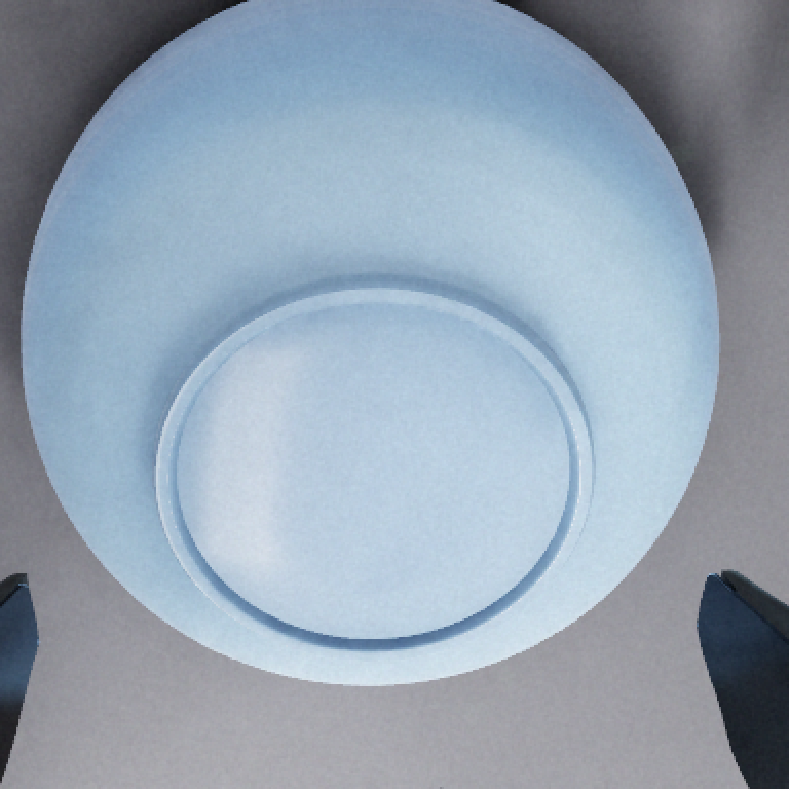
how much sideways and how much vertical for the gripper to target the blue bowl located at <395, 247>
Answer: Slide 0.4 centimetres to the right and 3.9 centimetres up.
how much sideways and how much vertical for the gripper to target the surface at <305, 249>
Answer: Slide 0.8 centimetres to the left and 3.8 centimetres up.
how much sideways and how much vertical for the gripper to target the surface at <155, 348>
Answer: Slide 3.0 centimetres to the left and 2.4 centimetres up.
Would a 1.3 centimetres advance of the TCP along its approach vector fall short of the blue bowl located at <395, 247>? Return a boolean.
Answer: true
